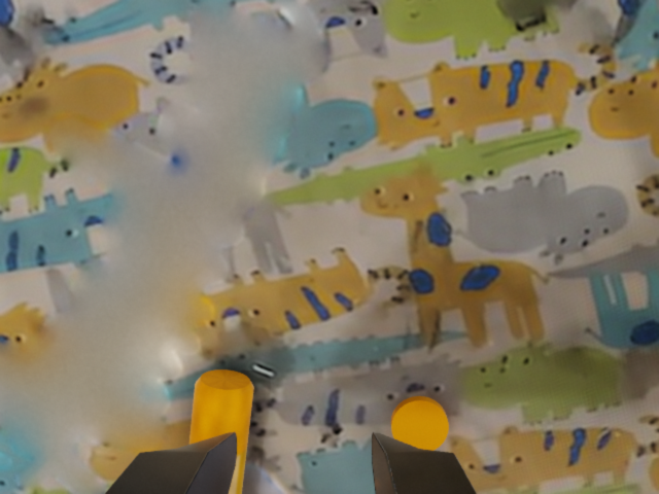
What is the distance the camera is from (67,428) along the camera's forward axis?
0.201 metres

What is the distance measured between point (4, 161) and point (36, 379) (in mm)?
65

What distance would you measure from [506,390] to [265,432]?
0.237 ft

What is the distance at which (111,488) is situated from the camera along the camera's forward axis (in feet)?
0.323

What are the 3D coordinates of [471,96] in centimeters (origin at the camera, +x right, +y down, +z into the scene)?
(3.8, -4.1, 17.8)

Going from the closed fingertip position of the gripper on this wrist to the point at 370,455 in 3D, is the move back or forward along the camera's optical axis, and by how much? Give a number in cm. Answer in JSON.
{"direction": "forward", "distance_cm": 4.9}

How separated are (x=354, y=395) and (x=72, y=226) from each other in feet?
0.312

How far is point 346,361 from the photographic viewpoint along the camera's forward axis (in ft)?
0.634

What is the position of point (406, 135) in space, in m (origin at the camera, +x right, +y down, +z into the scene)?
(0.021, -0.031, 0.181)

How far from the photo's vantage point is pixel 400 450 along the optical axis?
0.118m

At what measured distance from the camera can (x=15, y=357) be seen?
0.198m

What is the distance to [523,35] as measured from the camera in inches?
6.88

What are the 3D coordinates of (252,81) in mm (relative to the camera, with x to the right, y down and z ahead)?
(-21, -45, 179)

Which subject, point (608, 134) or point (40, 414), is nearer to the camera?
point (608, 134)

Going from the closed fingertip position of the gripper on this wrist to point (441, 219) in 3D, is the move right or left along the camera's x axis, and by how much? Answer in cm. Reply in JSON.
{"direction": "right", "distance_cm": 3.7}

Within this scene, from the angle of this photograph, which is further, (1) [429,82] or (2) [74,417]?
(2) [74,417]

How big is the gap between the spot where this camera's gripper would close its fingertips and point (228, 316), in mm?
55

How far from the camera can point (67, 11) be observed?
0.178 meters

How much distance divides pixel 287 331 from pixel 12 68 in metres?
0.106

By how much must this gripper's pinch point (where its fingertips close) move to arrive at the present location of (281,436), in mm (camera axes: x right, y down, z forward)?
(-9, 12, 49)

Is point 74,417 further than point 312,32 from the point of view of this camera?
Yes

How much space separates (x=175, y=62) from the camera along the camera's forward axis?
0.179 m

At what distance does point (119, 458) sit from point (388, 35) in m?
0.147

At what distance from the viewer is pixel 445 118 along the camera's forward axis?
0.588ft

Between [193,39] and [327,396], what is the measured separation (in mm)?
108
